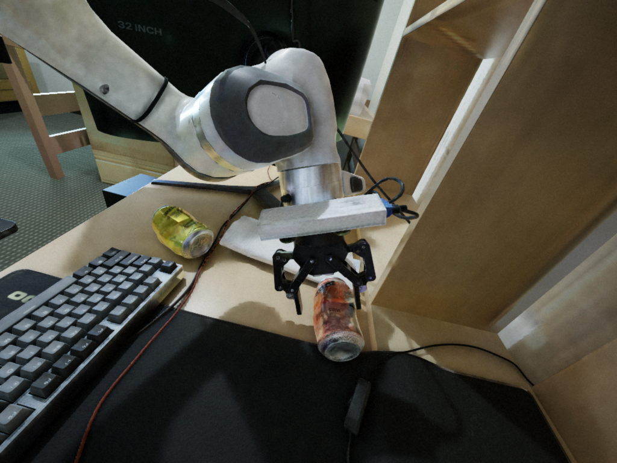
depth of the yellow can at (187,245)
Answer in cm. Return JSON. -> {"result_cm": 42.2}
Is the black inline switch at (357,413) in front of the dark cable at (154,320), as seen from the camera? Return JSON. -> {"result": true}
As seen in the photo, which lies farther from the camera: the red cable at (140,353) or point (564,337)? Return JSON. -> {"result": "point (564,337)"}
Depth of point (342,190) from the viewer in cm? Return JSON. -> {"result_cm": 31.4}
depth from camera for point (546,37)
Answer in cm. Return JSON. -> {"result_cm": 21.3}
What distance separates the red cable at (140,353) from the yellow can at (187,245) in cm? Return JSON. -> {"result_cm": 17.9}
